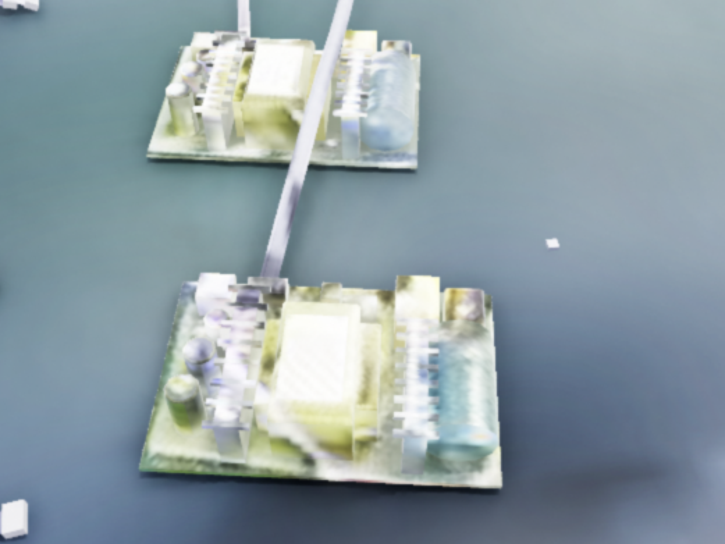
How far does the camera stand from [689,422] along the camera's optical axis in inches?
10.50

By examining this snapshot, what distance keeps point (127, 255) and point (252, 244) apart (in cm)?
4.5

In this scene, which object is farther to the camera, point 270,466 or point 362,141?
point 362,141

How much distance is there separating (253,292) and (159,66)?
0.521 ft

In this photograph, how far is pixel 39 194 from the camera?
12.97 inches

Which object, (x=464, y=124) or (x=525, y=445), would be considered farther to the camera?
(x=464, y=124)

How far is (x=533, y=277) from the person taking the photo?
30.4 centimetres

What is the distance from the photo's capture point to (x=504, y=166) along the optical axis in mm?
340

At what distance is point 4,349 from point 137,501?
7.4cm

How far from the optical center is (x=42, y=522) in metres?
0.245

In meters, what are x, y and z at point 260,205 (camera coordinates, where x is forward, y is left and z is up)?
(0.326, 0.038, 0.025)

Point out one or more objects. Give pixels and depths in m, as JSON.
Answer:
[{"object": "green circuit board", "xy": [281, 383], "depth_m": 0.241}]

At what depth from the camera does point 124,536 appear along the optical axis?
0.243m

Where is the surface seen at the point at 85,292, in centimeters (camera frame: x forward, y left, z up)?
(29.9, 9.5, -0.7)

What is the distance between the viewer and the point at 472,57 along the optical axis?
0.385 metres

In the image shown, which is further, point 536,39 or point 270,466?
point 536,39

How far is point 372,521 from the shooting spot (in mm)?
246

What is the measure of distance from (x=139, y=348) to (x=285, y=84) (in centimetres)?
11.4
